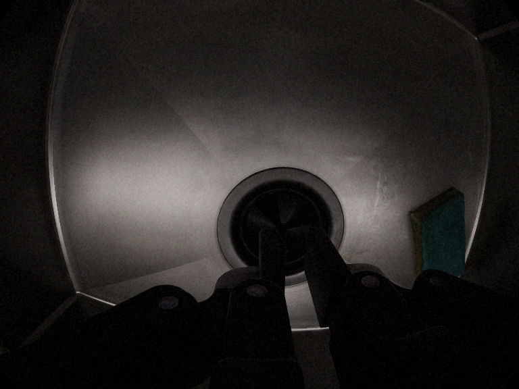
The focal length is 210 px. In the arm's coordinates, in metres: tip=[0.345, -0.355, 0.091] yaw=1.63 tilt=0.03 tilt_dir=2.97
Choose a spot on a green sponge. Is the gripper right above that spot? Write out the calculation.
Green sponge: at (431, 235)
Going straight down, the gripper lands at: (272, 195)
Error right in the picture ≈ 0.155 m
Error up in the picture ≈ -0.031 m
Picture right, in the arm's axes = (cos(yaw), sin(yaw)) = (cos(1.63), sin(1.63)) = (-0.059, 0.998)
Picture up, in the arm's axes = (-sin(yaw), cos(yaw)) = (-0.998, -0.059)
Move = error right · picture right + error up · picture up = 0.155 · (-0.059, 0.998) + (-0.031) · (-0.998, -0.059) = (0.022, 0.157) m
Goal = tip + move = (0.345, -0.355) + (0.022, 0.157) = (0.367, -0.198) m
Length of the move = √(0.022² + 0.157²) = 0.159 m
Lined up (within 0.02 m)? 0.159 ≥ 0.02, so no
